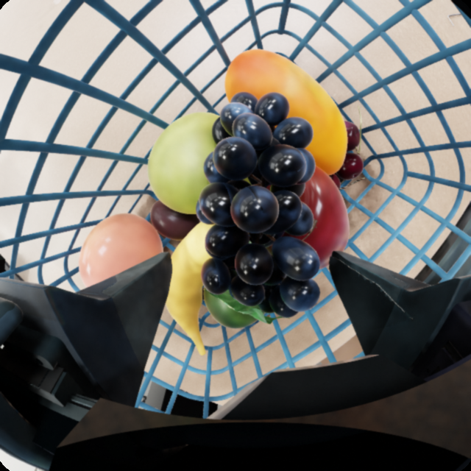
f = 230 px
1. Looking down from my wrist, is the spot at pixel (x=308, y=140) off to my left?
nope
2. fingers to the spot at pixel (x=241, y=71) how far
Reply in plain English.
About 0.114 m straight-line.
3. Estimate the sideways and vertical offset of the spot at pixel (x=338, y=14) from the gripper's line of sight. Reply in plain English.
0.093 m to the right and 0.210 m up.
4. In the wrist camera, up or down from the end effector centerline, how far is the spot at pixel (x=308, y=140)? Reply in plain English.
Target offset 0.060 m up.
